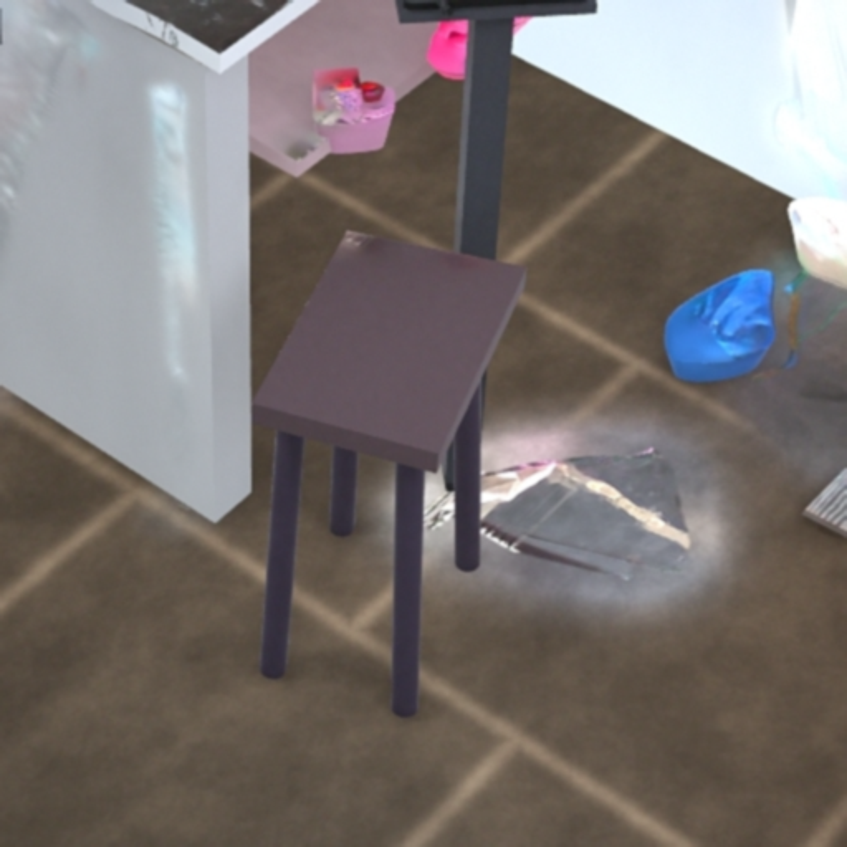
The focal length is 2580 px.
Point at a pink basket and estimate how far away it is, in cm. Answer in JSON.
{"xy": [353, 114], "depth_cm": 284.4}
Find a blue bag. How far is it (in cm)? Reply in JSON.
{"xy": [736, 315], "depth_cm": 340.6}
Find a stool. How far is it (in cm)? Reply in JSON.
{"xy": [361, 379], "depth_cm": 273.3}
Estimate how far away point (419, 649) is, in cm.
295.4
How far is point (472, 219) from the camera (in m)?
2.938
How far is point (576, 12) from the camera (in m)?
2.720
